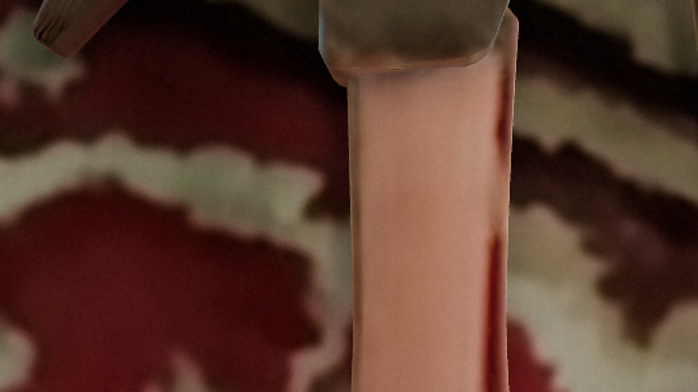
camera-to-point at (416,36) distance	6 inches
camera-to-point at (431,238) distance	6 inches
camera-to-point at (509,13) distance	6 inches
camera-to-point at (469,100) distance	6 inches
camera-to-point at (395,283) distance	6 inches
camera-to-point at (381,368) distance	6 inches
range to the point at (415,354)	6 inches
